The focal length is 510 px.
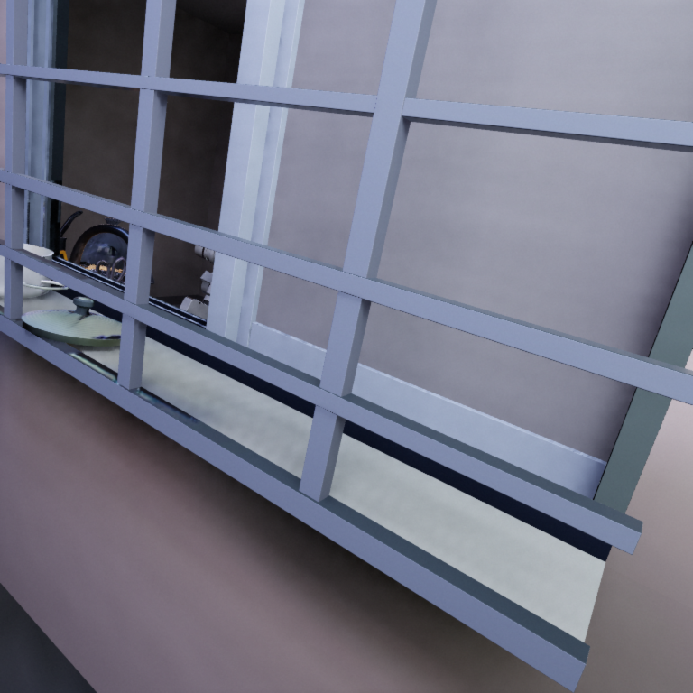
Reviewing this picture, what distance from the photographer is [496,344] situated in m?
0.701

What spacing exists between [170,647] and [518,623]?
996 millimetres

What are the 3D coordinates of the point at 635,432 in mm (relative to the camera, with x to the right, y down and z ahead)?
(329, 98, 578)

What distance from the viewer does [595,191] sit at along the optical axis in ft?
2.003

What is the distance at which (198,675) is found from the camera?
1112 millimetres

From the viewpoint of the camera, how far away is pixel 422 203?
0.734m

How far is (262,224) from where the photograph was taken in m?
0.888

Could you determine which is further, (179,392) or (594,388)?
(179,392)

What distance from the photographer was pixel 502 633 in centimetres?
46.6

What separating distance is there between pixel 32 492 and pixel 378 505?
49.56 inches

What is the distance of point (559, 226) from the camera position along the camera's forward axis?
637 millimetres

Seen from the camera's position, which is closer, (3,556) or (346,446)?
(346,446)

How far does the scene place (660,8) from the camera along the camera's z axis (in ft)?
1.818

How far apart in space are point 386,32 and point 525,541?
71.4cm

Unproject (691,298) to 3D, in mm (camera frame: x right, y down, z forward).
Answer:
(362, -51, 533)

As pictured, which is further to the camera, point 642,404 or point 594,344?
point 642,404

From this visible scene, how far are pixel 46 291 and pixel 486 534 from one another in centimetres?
107.1
